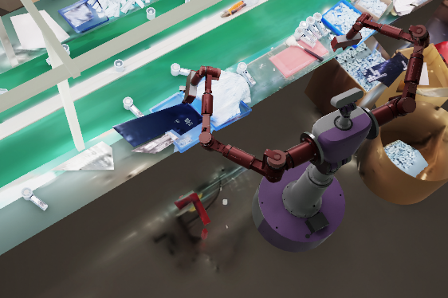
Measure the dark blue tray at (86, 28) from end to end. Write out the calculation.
Real size: about 23.5 cm
Endpoints: (68, 23), (101, 6)
Size in the image = sqrt((101 - 68)^2 + (23 - 6)^2) = 37 px
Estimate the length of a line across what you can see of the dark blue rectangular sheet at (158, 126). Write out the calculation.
Real size: about 44.5 cm
Endpoints: (124, 138), (199, 113)
Size in the image = sqrt((199 - 124)^2 + (138 - 113)^2) = 79 px
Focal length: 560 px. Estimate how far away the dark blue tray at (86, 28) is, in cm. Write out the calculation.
Distance from the camera = focal length * real size / size in the image = 560 * 23.5 / 37 = 355.7 cm
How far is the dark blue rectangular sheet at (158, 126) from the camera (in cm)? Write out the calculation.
Distance from the camera = focal length * real size / size in the image = 560 * 44.5 / 79 = 315.4 cm
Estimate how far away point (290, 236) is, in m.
3.414
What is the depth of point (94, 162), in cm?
304.9
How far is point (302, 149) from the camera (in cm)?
267.1
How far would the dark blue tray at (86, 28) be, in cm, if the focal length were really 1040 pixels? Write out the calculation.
Distance from the camera = focal length * real size / size in the image = 1040 * 23.5 / 37 = 660.5 cm
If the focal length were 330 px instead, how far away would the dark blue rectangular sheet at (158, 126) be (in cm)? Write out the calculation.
Distance from the camera = focal length * real size / size in the image = 330 * 44.5 / 79 = 185.9 cm
